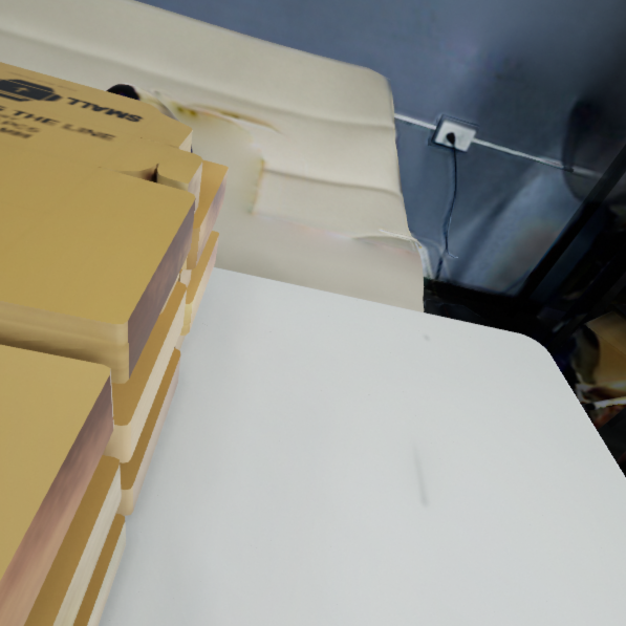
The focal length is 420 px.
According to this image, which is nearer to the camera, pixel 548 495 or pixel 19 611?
pixel 19 611

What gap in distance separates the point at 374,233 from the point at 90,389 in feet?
3.716

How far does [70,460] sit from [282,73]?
1342 mm

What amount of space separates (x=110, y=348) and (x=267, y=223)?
1016 millimetres

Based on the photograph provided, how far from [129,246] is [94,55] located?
4.309 feet

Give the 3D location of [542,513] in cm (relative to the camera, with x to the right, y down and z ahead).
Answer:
(16.7, 14.6, 30.7)

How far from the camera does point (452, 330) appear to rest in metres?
0.452

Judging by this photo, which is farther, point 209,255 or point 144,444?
point 209,255

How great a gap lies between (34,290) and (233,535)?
0.176m

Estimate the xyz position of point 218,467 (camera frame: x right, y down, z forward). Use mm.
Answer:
(-61, 99, 266)

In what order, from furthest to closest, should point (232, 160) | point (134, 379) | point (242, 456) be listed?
point (232, 160)
point (242, 456)
point (134, 379)

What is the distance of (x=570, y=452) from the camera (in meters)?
0.362

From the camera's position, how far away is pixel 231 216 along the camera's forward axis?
1107 mm

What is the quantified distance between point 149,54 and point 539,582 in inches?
55.48

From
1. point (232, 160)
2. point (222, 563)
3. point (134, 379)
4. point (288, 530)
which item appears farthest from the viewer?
point (232, 160)

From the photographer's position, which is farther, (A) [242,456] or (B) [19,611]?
(A) [242,456]

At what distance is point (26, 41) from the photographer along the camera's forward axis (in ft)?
3.665

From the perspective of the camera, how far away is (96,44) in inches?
45.08

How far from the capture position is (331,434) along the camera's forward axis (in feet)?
1.014

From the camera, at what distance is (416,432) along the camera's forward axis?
13.09 inches

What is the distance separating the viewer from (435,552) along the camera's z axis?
0.264m

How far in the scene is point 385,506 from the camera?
27.7cm

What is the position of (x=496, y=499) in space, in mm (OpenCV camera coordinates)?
(133, 136, 305)
